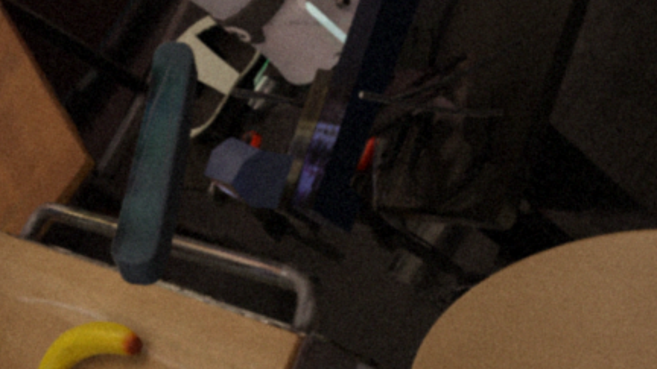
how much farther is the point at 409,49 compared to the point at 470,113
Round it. around 0.6m
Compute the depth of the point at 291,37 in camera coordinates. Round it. around 1.3m
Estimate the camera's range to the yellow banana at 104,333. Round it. around 1.2m
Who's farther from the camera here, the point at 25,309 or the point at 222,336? the point at 25,309
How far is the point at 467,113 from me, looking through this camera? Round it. around 0.8m
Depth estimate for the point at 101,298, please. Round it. around 1.3m
